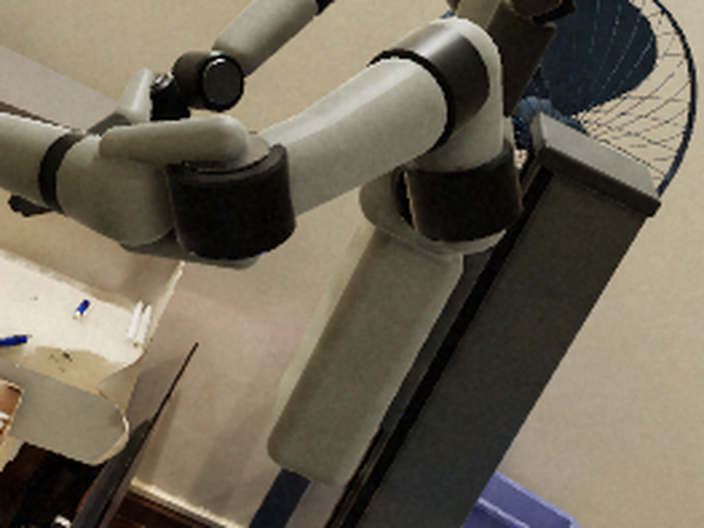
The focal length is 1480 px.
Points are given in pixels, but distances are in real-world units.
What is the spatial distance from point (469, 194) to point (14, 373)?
1.747 feet

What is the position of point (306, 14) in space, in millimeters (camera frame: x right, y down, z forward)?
(-49, -273, 1678)

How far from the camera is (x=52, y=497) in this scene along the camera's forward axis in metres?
2.530

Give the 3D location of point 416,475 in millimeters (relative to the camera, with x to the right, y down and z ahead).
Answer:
(66, 218, 1520)

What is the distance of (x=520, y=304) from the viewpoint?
1439mm

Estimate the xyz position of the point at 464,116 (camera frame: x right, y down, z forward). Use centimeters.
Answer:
(9.1, -11.7, 120.2)

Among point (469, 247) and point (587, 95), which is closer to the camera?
point (469, 247)

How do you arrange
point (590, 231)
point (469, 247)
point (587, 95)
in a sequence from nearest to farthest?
point (469, 247), point (590, 231), point (587, 95)

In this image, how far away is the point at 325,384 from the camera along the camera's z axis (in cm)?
144.7

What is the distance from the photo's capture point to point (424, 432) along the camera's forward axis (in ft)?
4.921

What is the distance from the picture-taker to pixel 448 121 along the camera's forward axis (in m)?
1.190

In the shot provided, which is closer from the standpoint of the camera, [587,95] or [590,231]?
[590,231]

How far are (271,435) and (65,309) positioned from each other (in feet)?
1.351

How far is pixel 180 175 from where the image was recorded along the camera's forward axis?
1.052 metres

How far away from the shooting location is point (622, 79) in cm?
199.9

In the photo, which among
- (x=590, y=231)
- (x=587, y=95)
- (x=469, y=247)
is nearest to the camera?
(x=469, y=247)

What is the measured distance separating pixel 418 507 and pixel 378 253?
0.992 feet

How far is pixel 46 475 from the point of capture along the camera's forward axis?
2505 mm

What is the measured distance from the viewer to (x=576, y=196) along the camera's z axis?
4.572 feet

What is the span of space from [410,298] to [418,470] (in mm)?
211

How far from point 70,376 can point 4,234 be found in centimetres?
26.2

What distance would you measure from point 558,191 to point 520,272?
3.46 inches
